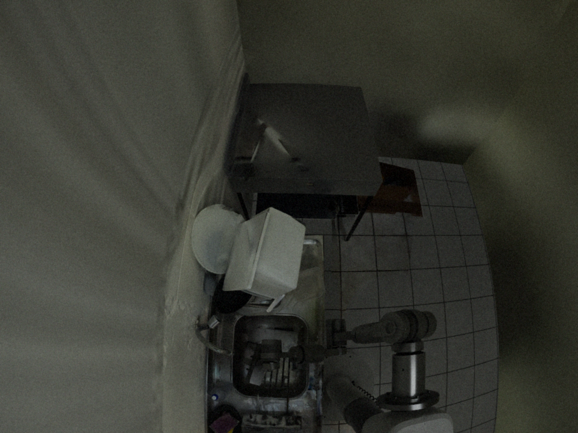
The z-distance from the camera to the spot at (228, 306) is 100 centimetres.
The z-distance from the camera to the metal tap located at (211, 346) is 71 centimetres.
The z-distance from the camera to the round white disc located at (215, 229) is 99 centimetres.
